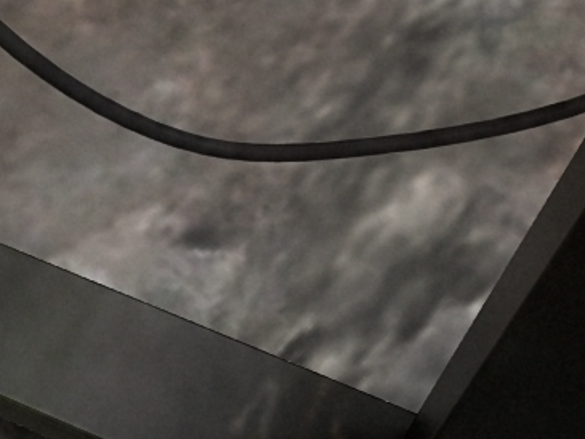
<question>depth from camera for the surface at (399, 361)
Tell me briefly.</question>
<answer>That's 669mm.</answer>
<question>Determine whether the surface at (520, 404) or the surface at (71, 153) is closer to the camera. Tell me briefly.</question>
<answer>The surface at (520, 404) is the nearer one.</answer>
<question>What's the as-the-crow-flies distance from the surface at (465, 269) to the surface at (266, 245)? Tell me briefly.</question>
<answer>That's roughly 109mm.</answer>
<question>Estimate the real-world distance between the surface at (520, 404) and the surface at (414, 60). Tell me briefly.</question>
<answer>Somewhere around 405mm.</answer>
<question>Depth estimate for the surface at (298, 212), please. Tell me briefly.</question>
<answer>The surface at (298, 212) sits about 708mm away.</answer>
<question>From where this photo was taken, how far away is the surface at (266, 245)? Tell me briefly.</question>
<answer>Roughly 693mm from the viewpoint.</answer>
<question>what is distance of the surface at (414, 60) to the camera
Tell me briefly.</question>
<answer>The surface at (414, 60) sits about 777mm away.</answer>
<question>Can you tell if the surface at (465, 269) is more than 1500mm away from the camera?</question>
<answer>Nope.</answer>
